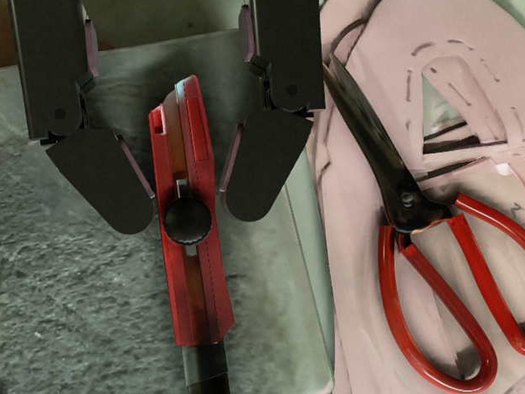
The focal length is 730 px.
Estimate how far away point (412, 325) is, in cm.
39.6
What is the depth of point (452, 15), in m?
0.441
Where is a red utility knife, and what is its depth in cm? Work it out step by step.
Pixel: (181, 168)
Opposite edges: (161, 240), (218, 233)
Size in the image = √((218 - 161)² + (240 - 233)²) = 57 px
Real size ≈ 2.6 cm
Depth = focal length · real size / size in the image = 730 · 2.6 / 57 = 33.3 cm
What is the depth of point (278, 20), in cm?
32.1
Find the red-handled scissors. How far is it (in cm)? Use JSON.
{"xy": [383, 164], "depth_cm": 41.0}
